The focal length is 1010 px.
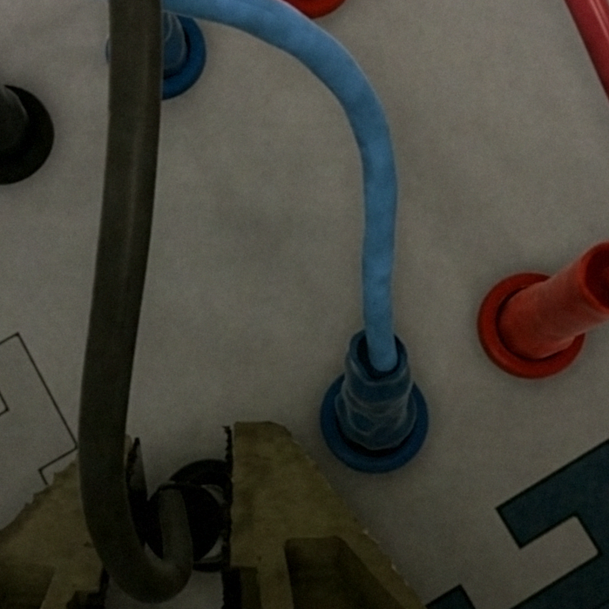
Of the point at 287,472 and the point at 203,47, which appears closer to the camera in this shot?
the point at 287,472

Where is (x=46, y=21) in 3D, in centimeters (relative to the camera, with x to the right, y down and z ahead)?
(-3.5, -3.8, 13.6)

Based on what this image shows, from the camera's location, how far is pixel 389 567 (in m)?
0.078

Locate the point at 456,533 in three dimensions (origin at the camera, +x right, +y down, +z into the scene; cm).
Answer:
(1.8, 2.8, 12.4)

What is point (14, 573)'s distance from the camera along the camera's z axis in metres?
0.079

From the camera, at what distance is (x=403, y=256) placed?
130 millimetres

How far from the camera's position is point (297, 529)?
0.082 m

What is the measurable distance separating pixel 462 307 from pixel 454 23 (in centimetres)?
3.9

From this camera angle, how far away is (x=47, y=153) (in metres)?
0.132

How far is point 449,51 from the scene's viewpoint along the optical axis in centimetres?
13.5

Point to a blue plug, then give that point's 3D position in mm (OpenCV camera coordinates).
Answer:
[368, 417], at (7, 12, 111)

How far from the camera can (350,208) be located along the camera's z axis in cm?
13.1

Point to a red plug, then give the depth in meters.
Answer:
(563, 317), 0.105 meters

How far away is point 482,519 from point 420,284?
0.030 meters

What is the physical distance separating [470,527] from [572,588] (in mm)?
14

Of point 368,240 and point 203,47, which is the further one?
point 203,47

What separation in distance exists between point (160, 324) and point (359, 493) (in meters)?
0.032

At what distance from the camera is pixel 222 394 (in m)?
0.127
